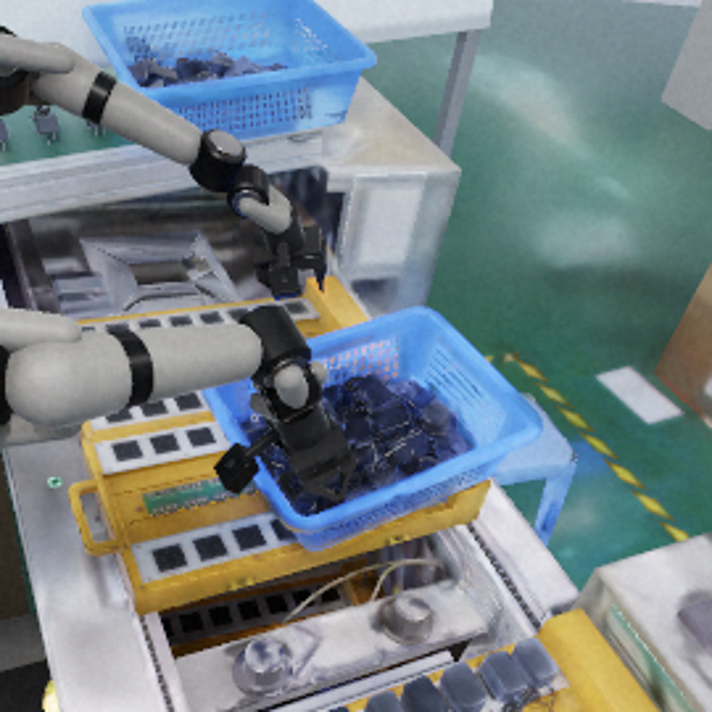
the blue basket at (425,441) distance from lens: 118.4 cm.
depth at the spot at pixel (243,615): 150.9 cm.
distance from camera to the spot at pixel (323,301): 157.2 cm.
